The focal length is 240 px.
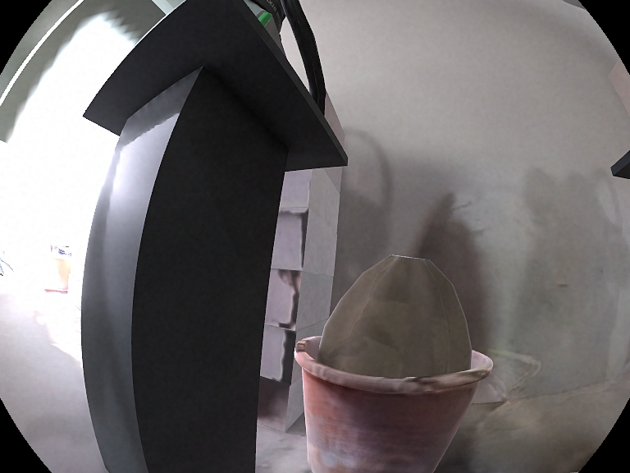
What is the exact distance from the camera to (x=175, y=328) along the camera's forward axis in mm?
130

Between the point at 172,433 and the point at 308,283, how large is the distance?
32.2cm

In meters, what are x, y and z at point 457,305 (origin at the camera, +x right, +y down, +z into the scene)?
(0.204, 0.098, 0.300)

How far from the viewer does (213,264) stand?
164 millimetres

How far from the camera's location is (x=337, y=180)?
583mm

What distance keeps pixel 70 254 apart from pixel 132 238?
1.318m

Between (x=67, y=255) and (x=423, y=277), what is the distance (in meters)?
1.468

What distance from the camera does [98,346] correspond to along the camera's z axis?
12.1cm

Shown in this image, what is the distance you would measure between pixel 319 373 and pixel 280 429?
9.74 inches

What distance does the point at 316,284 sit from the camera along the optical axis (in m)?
0.455

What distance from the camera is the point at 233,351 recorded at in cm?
17.9

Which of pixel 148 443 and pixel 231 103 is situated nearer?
pixel 148 443

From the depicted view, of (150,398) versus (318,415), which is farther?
(318,415)

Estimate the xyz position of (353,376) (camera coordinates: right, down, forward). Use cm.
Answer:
(3.4, 12.4, 19.0)

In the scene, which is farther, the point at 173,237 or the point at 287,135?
the point at 287,135

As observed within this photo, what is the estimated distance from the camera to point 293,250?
0.402 meters

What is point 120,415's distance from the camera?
99mm
